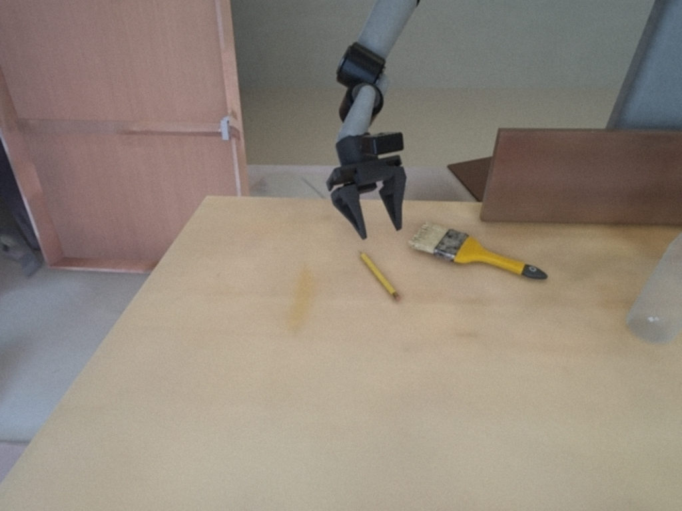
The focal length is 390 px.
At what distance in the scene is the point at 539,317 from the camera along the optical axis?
21.48 inches

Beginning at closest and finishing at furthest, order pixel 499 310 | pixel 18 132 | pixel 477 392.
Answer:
pixel 477 392, pixel 499 310, pixel 18 132

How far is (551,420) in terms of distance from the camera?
1.394 feet

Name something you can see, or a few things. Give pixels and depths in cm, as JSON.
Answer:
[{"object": "paint brush", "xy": [442, 242], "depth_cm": 66.1}, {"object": "brown wooden board", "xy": [635, 164], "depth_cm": 66.3}]

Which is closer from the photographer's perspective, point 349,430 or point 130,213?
point 349,430

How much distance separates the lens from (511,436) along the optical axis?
1.350ft

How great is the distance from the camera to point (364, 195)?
2460 millimetres

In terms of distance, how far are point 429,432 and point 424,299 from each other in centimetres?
20.7

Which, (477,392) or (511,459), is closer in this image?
(511,459)

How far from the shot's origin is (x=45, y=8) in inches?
59.93

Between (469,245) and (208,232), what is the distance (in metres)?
0.466

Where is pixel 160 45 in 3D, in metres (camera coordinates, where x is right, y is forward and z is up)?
(-0.705, 1.542, 0.822)

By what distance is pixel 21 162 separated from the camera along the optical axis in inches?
68.72

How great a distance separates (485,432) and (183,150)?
1676 millimetres

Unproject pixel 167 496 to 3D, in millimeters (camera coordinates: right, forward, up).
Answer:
(-163, 370, -226)

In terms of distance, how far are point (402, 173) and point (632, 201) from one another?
0.454 meters

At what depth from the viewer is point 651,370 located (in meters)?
0.474

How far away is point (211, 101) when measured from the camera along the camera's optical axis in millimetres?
1616
